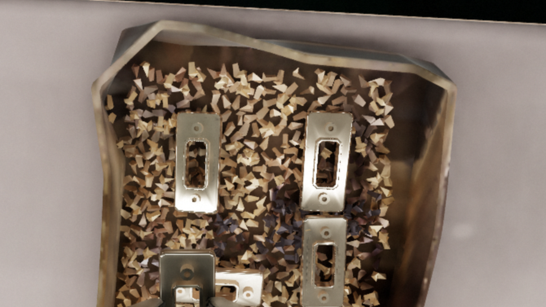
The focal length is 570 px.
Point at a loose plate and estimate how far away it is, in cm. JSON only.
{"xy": [336, 193], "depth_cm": 22.0}
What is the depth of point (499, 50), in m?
0.217
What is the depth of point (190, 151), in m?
0.226
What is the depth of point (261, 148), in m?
0.223
